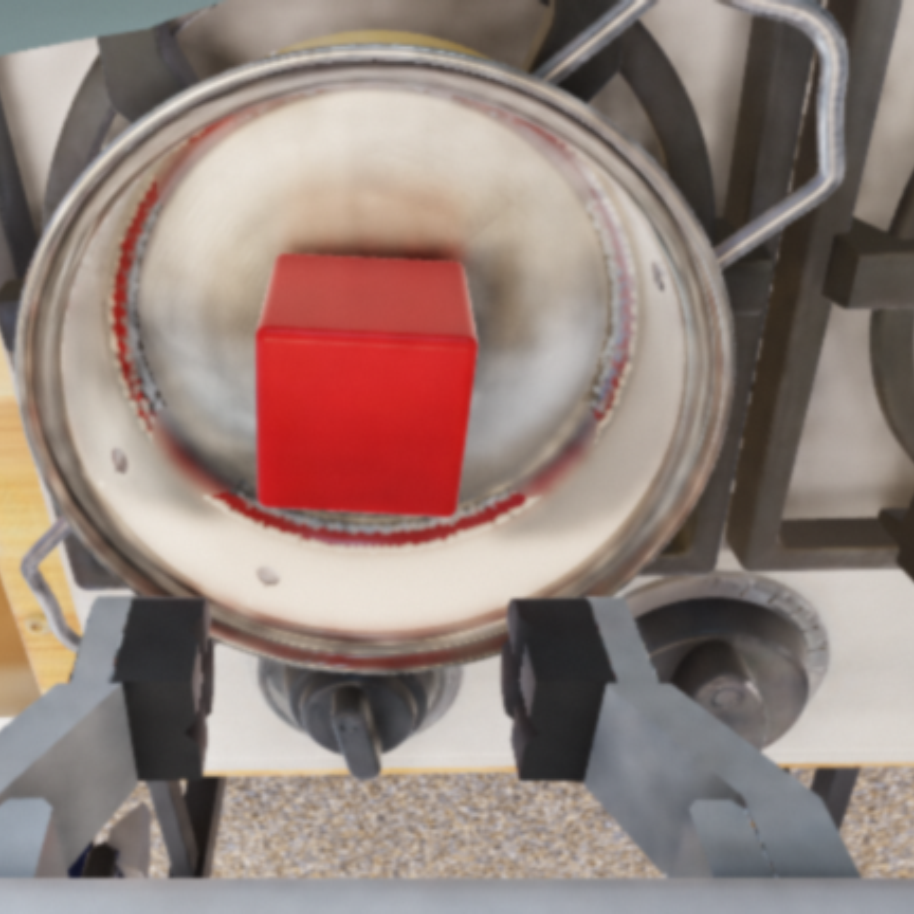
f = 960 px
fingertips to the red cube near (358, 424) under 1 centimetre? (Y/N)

N.

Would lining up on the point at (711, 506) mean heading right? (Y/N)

Y.

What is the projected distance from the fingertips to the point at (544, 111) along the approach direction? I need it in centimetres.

~1.8 centimetres.

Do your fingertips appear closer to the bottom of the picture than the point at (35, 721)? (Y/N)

N.

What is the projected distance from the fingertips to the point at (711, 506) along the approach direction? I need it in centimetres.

~5.4 centimetres.

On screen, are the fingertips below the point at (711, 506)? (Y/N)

Y.

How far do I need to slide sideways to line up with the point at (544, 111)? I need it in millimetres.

21 millimetres to the right.

